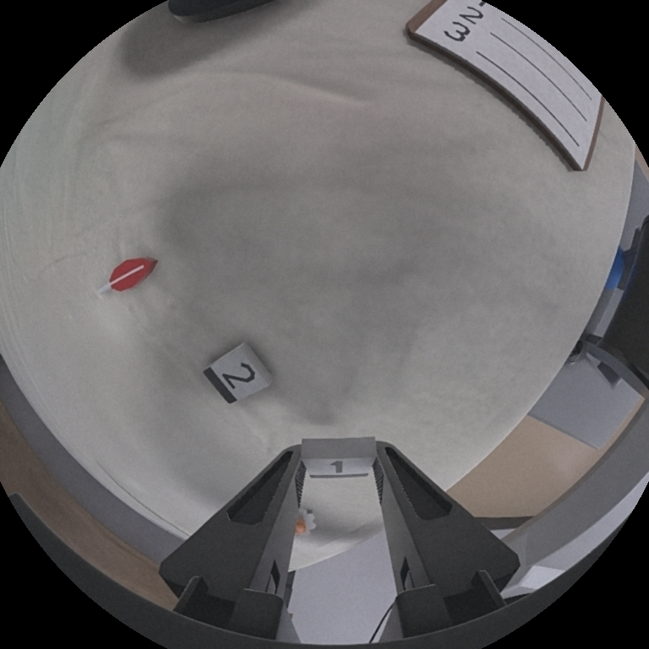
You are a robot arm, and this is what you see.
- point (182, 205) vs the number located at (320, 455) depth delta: 3.1 centimetres
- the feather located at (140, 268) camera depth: 11.6 centimetres
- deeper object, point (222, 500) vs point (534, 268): point (222, 500)
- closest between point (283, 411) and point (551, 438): point (283, 411)
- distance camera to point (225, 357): 12.7 centimetres
